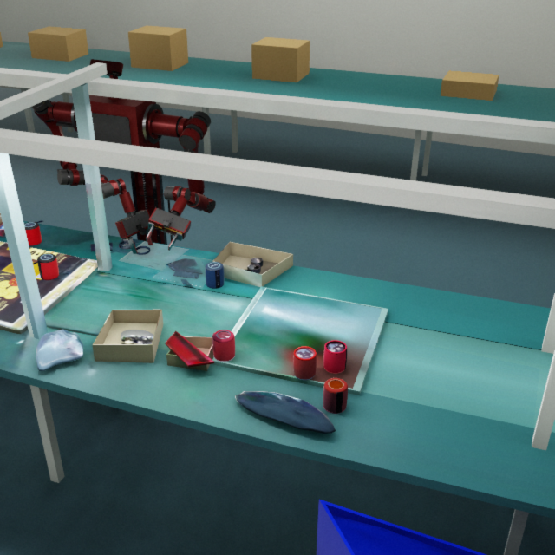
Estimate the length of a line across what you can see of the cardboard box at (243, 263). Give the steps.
Physical size ≈ 29.8 cm
Opposite edges: (215, 258), (284, 272)
Size in the image = √((284 − 215)² + (272 − 258)²) = 70 px
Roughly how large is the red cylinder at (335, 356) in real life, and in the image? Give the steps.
Physical size ≈ 11.4 cm
Opposite edges: (335, 339), (335, 373)
Size in the image = 373 − 339 = 34 px
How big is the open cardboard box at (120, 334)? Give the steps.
Physical size ≈ 21.4 cm
Opposite edges: (98, 334), (160, 336)
Size in the image = √((160 − 98)² + (336 − 334)²) = 62 px
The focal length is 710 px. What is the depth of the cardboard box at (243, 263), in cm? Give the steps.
Depth = focal length × physical size ÷ size in the image = 710 × 29.8 ÷ 70 = 302.3 cm
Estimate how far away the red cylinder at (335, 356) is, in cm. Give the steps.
Depth = focal length × physical size ÷ size in the image = 710 × 11.4 ÷ 34 = 238.1 cm
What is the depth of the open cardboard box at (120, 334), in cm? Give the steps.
Depth = focal length × physical size ÷ size in the image = 710 × 21.4 ÷ 62 = 245.1 cm
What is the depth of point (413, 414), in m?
2.230
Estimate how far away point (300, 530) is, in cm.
276.5
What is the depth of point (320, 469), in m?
3.043
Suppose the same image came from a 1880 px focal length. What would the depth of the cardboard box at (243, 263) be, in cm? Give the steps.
Depth = focal length × physical size ÷ size in the image = 1880 × 29.8 ÷ 70 = 800.3 cm
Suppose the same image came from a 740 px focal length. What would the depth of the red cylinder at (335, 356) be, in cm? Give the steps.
Depth = focal length × physical size ÷ size in the image = 740 × 11.4 ÷ 34 = 248.1 cm
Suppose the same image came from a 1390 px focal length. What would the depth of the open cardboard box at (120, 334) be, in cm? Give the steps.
Depth = focal length × physical size ÷ size in the image = 1390 × 21.4 ÷ 62 = 479.8 cm
